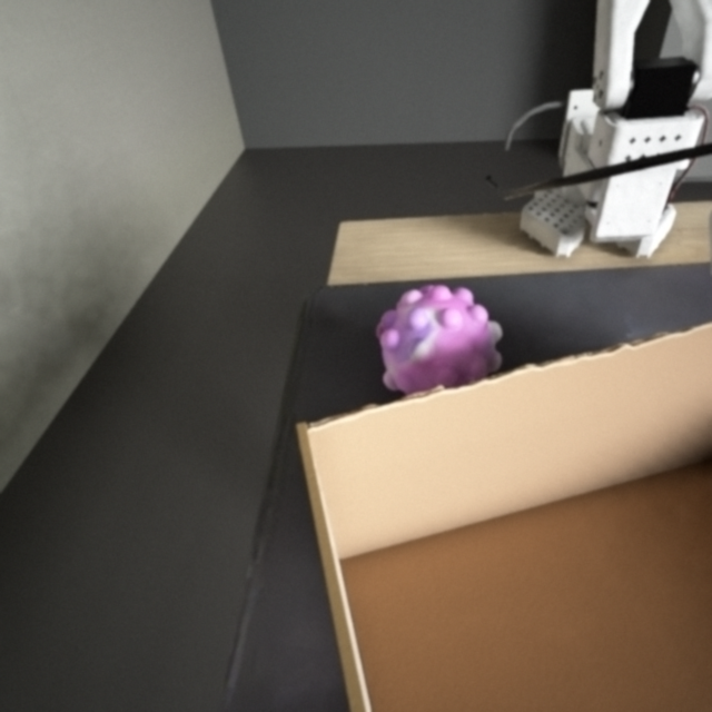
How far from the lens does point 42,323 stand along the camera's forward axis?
1.340m

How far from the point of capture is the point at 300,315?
348mm

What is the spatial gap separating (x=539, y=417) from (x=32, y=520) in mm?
1288

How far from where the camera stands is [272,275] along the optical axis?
1.849 m

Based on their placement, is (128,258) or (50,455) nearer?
(50,455)

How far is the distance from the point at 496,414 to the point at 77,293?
159.6 centimetres

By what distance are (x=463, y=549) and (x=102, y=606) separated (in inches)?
39.71

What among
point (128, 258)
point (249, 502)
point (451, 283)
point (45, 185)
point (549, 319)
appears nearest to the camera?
point (549, 319)

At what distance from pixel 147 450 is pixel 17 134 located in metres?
0.880

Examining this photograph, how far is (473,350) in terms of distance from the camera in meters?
0.236

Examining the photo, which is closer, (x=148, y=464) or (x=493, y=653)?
(x=493, y=653)

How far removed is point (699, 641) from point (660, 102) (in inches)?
10.75

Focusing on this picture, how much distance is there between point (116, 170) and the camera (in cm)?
169.5

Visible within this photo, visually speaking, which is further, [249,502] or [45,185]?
[45,185]

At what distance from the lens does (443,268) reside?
0.383 m

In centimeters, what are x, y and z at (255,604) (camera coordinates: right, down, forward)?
(-4.1, 10.0, 19.8)

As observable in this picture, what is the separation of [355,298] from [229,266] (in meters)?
1.679

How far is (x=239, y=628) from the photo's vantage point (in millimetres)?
192

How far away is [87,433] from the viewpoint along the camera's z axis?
131.4cm

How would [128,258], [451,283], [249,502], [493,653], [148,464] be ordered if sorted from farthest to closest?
[128,258] → [148,464] → [249,502] → [451,283] → [493,653]

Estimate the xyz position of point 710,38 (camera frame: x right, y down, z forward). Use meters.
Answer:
(0.192, -0.172, 0.267)

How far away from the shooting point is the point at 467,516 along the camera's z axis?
20.9 cm

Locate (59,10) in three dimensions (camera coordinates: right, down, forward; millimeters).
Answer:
(-864, -1007, 1435)
